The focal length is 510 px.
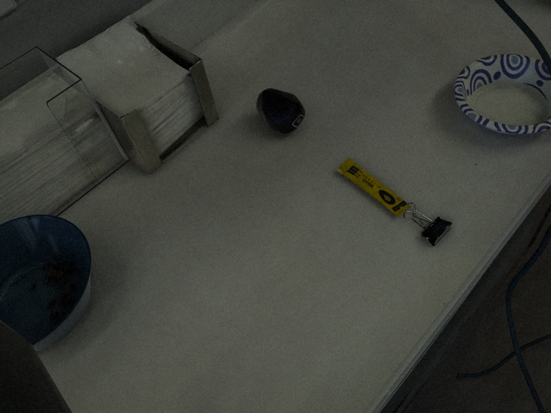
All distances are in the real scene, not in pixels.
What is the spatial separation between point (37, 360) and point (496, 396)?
4.607ft

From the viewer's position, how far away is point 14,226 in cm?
61.8

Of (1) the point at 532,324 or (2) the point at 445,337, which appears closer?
(2) the point at 445,337

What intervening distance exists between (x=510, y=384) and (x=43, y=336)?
1.20 m

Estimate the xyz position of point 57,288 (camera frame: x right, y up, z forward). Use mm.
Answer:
(-267, -100, 621)

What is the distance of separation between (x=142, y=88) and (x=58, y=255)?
0.805 ft

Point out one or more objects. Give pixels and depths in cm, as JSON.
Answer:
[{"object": "yellow condiment packet", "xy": [372, 184], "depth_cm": 65.2}, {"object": "clear acrylic napkin holder", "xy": [71, 105], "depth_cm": 62.6}, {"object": "patterned dish", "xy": [508, 88], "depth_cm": 73.0}, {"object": "metal napkin holder", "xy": [134, 134], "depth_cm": 65.9}, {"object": "binder clip", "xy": [437, 228], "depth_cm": 59.9}]

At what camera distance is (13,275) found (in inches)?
25.11

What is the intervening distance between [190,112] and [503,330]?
109.9 cm

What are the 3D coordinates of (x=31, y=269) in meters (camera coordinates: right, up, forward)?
(-0.310, -0.080, 0.647)

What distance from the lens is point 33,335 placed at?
0.59m

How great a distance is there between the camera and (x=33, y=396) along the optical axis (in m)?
0.10

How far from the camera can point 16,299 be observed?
2.042 feet

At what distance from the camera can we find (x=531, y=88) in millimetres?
717

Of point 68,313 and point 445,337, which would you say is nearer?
point 68,313

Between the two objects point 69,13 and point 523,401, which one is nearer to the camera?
point 69,13

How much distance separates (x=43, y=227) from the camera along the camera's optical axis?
622 mm

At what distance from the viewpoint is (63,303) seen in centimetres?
60.6
